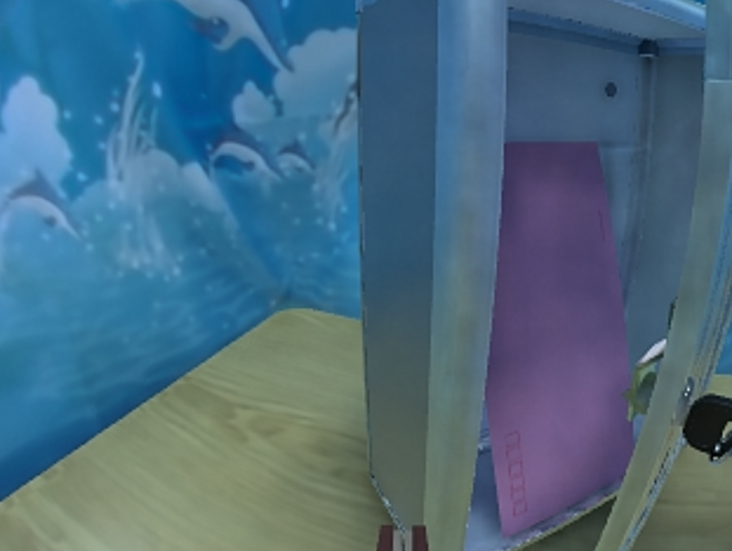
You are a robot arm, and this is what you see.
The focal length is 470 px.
Which lies at the greater depth: the spot at x=168, y=549 or the small black key at x=702, y=417?
Answer: spot at x=168, y=549
Which lies at the greater depth: the silver mailbox at x=683, y=71 or the spot at x=283, y=420?
Answer: spot at x=283, y=420
Which lies at the greater depth: the spot at x=394, y=293 or the spot at x=144, y=474?
Answer: spot at x=144, y=474
Which lies at the greater depth: the spot at x=551, y=462 or the spot at x=657, y=439?
Answer: spot at x=551, y=462
How far away from the viewer does the spot at x=523, y=241 sit? [inches] Number only.
Answer: 9.3
Measure the straight-line distance from the silver mailbox at x=683, y=71 to the small black key at x=702, y=417. [inches] Number only.
Answer: 9.0
